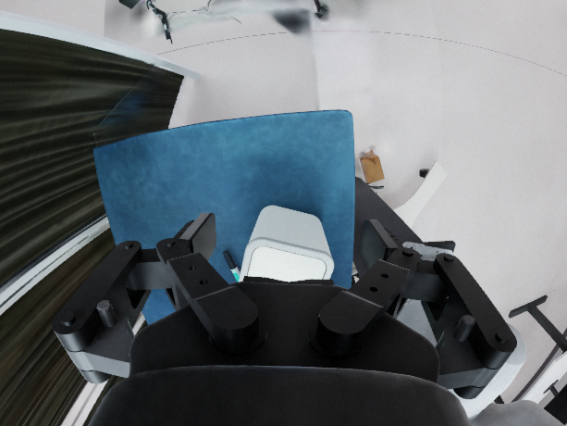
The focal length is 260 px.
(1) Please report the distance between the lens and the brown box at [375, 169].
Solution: 45.2 inches
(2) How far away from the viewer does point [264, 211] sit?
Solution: 19.7 inches
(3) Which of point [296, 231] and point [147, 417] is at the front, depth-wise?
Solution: point [147, 417]
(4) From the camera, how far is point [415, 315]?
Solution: 15.9 inches
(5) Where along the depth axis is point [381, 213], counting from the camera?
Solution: 30.7 inches
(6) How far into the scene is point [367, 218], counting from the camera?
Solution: 29.4 inches
